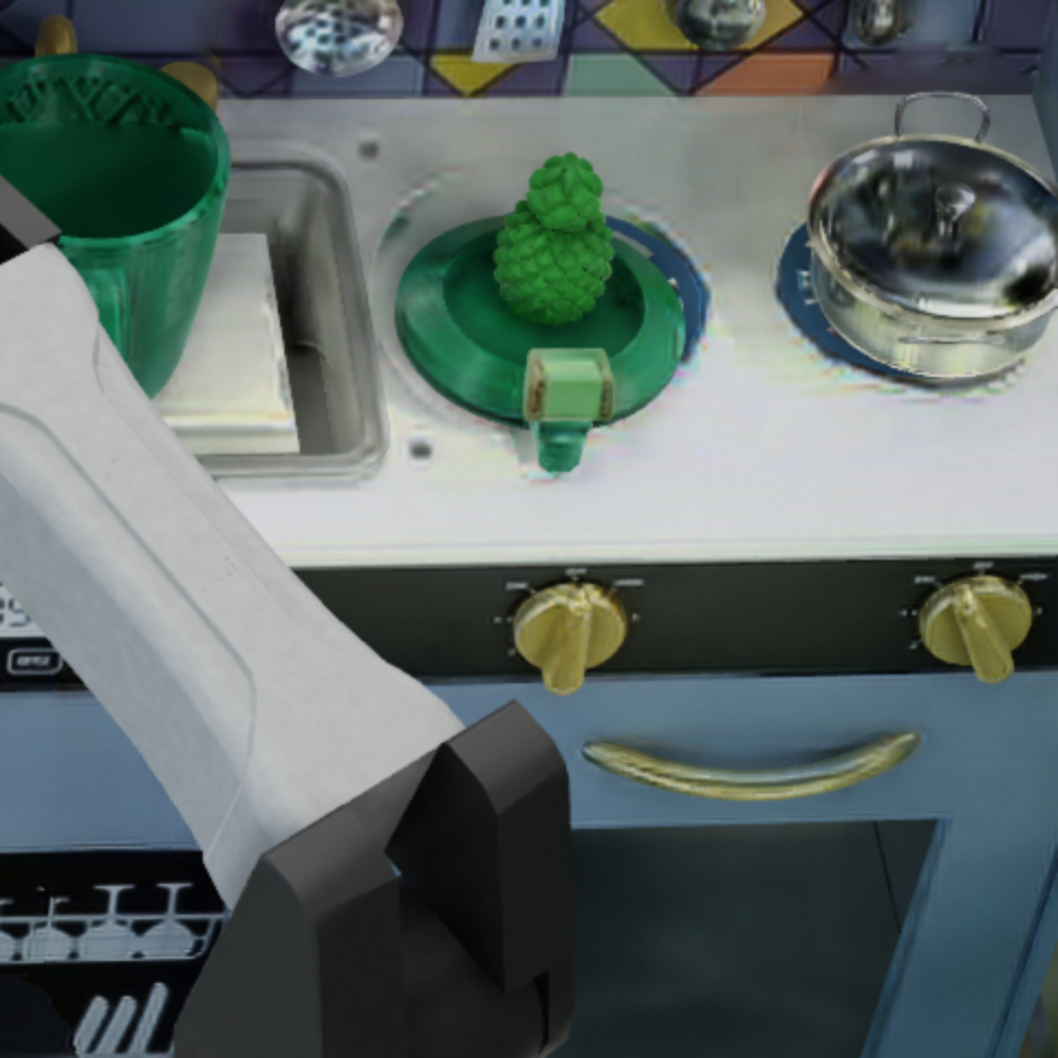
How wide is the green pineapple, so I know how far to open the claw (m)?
0.04
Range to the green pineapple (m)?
1.96
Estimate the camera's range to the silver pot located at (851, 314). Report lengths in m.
1.99
